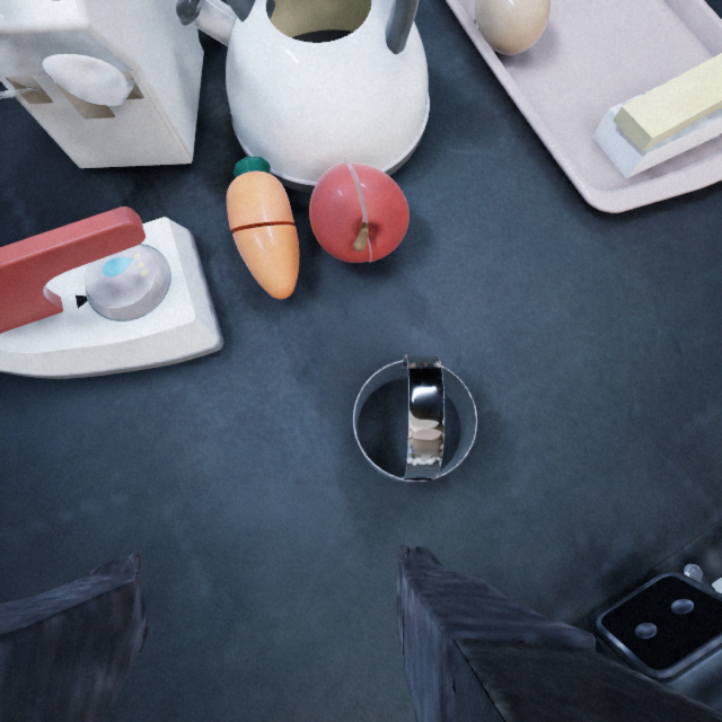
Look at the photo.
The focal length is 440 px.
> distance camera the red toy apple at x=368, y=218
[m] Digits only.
0.215
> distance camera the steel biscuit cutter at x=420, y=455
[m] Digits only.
0.160
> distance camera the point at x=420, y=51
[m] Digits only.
0.238
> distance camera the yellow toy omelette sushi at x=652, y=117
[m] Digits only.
0.236
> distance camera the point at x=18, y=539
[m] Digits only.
0.219
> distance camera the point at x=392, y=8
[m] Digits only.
0.206
